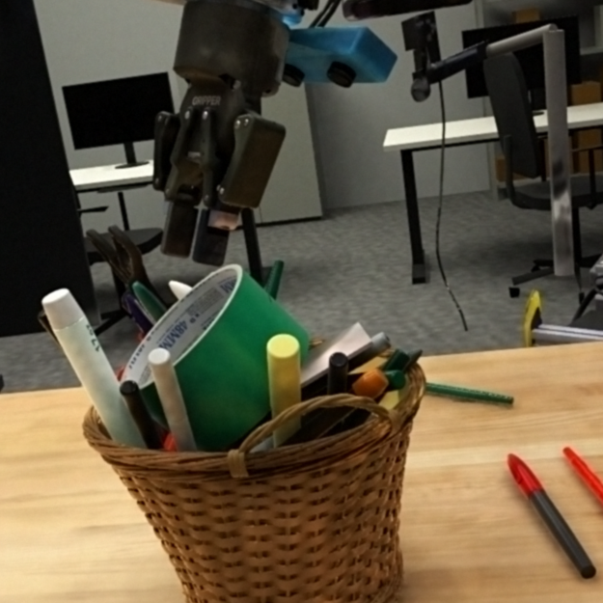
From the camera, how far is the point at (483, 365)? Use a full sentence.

From where the picture was taken, the point at (483, 365) is about 84.0 cm away.

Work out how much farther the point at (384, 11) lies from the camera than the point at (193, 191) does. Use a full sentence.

The point at (384, 11) is farther from the camera than the point at (193, 191) by 60.0 cm.

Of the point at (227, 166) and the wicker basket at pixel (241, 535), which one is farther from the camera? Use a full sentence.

Of the wicker basket at pixel (241, 535) and the point at (227, 166), the more remote from the camera is the point at (227, 166).

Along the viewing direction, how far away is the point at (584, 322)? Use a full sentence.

The point at (584, 322) lies at roughly 119.0 cm from the camera.

